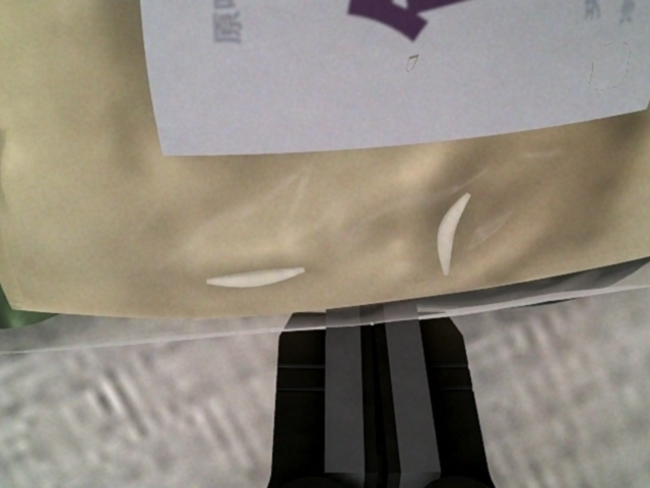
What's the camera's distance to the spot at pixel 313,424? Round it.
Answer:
I'd estimate 12cm.
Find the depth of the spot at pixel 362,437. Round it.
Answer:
12cm or so.
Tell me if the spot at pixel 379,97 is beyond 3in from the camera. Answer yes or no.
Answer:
yes
